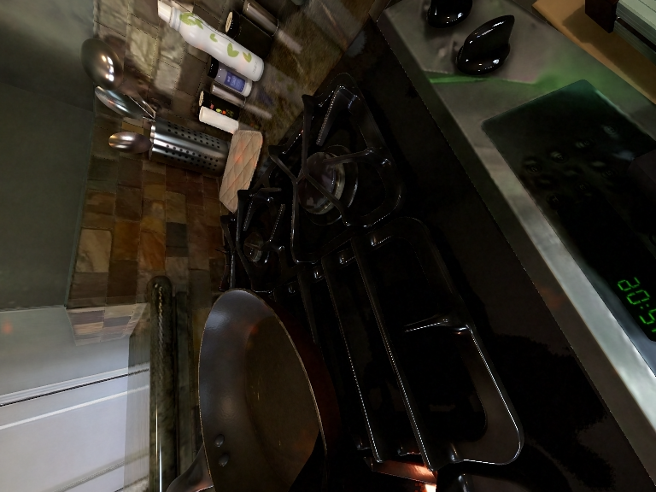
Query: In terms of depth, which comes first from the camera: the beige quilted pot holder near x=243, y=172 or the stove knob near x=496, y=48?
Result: stove knob
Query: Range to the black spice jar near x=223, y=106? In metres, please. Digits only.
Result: 0.620
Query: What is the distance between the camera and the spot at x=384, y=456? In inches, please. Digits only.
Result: 8.3
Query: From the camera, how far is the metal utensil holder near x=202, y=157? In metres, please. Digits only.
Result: 0.657
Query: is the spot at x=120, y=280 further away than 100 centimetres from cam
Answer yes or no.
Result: no
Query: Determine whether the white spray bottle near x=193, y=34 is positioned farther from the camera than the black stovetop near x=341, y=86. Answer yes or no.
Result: yes
